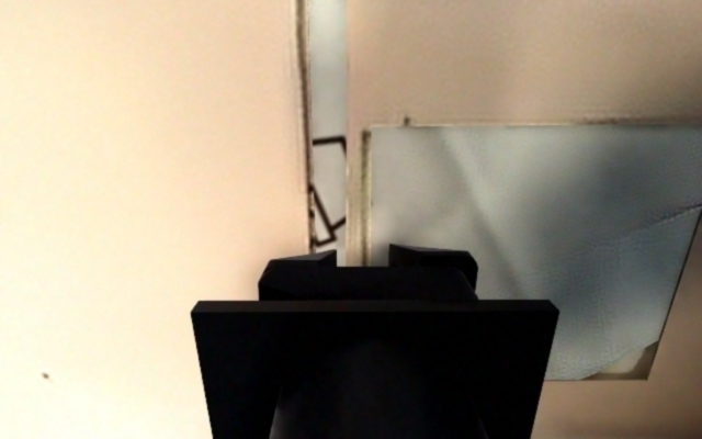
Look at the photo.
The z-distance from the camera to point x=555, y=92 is 187 millimetres.
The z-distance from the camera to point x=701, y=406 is 256 millimetres.
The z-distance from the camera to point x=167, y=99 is 190 millimetres.
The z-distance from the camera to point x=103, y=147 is 198 millimetres.
